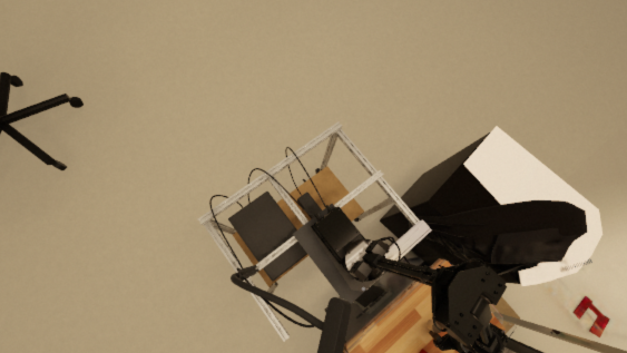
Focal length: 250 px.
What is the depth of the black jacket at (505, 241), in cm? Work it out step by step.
Physical size ≈ 21.2 cm
Endpoints: (500, 205), (510, 270)
Size in pixels = √((510 − 500)² + (270 − 205)²) = 66 px
Depth = focal length × physical size / size in pixels = 250 × 21.2 / 66 = 80.3 cm
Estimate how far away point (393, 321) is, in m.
0.705
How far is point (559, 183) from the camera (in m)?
0.880
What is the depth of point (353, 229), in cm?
67.8
